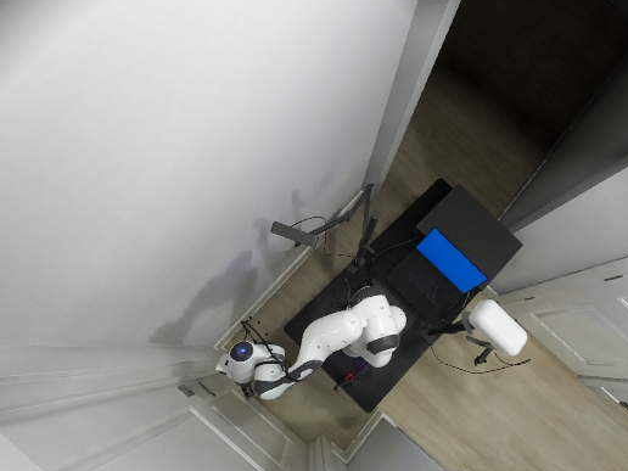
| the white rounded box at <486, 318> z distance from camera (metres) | 1.08 |
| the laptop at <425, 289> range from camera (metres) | 1.83 |
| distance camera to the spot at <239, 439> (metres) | 1.54 |
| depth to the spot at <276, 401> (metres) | 2.43 |
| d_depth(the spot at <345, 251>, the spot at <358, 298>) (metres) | 1.65 |
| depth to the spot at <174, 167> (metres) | 0.91 |
